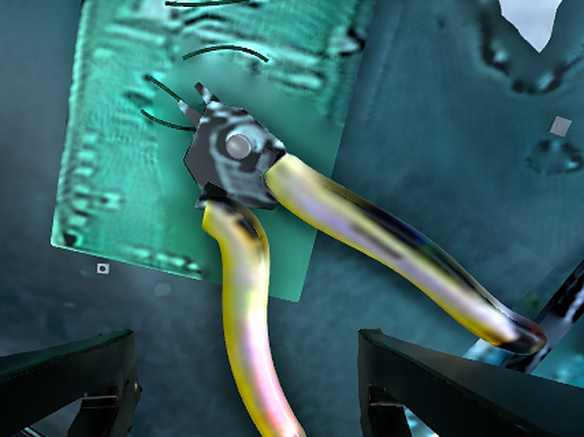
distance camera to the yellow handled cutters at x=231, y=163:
121 mm
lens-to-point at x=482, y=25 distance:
126 mm
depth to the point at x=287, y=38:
121 mm
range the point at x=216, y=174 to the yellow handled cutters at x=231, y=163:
5 mm
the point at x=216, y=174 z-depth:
122 mm
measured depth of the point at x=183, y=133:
126 mm
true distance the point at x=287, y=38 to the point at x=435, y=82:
44 mm
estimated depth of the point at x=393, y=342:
85 mm
